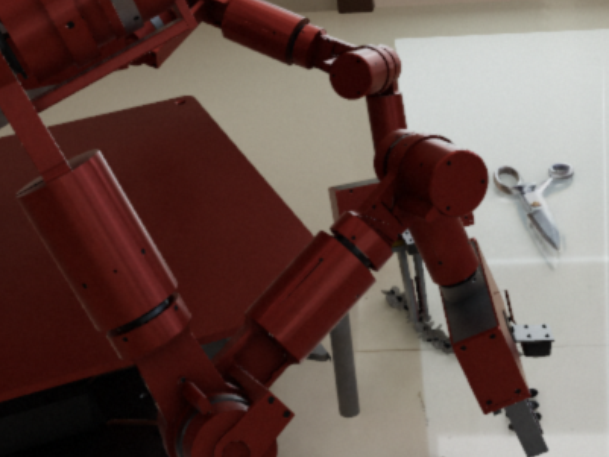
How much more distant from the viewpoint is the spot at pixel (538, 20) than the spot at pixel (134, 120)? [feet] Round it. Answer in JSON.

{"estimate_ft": 3}

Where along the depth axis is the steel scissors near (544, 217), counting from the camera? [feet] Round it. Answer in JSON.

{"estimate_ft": 6}

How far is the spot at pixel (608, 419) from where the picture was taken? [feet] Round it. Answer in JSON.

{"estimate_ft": 5}

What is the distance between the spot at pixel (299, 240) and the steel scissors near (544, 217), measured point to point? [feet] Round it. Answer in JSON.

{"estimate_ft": 2}

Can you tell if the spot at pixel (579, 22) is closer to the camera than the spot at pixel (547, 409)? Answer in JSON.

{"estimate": false}

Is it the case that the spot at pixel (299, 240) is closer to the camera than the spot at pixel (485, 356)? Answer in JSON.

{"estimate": false}

